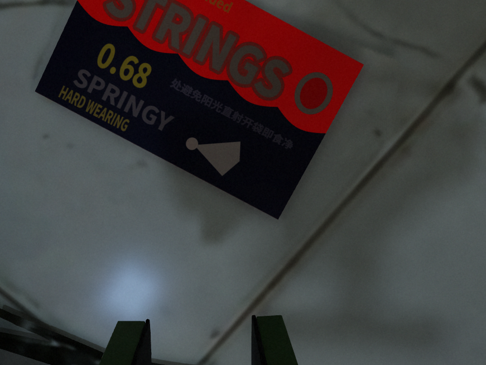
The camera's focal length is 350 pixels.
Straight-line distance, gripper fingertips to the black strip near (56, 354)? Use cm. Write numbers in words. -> Eleven centimetres.
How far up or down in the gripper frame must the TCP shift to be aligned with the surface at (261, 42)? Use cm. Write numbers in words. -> Up by eleven centimetres.
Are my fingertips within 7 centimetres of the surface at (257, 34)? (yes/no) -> No.
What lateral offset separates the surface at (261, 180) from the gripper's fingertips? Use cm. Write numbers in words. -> Right by three centimetres.
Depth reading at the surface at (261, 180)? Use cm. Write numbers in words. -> Sixteen centimetres.
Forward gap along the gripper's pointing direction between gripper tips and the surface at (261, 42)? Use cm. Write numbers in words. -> Seven centimetres.
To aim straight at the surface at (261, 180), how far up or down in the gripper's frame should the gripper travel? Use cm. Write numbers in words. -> Up by five centimetres.
